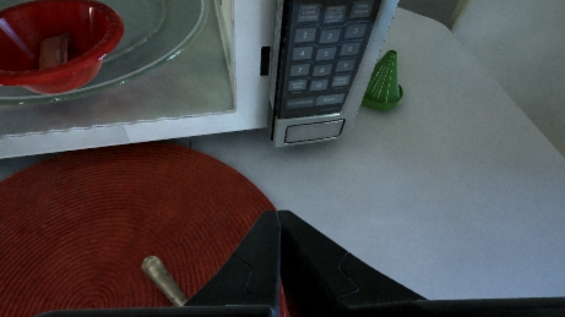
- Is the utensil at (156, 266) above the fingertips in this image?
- No.
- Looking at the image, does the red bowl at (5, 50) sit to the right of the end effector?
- no
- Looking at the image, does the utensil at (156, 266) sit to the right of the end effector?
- no
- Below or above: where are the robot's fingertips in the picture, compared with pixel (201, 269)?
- The robot's fingertips appear above pixel (201, 269) in the picture.
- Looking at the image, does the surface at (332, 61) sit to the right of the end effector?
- yes
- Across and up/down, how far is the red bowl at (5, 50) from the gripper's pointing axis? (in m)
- Go 0.256 meters to the left and 0.055 meters up.
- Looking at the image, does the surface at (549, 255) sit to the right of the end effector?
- yes
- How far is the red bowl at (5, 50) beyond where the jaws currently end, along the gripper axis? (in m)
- 0.259 meters ahead.
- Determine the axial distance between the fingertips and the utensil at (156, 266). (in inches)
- About 6.2 inches.
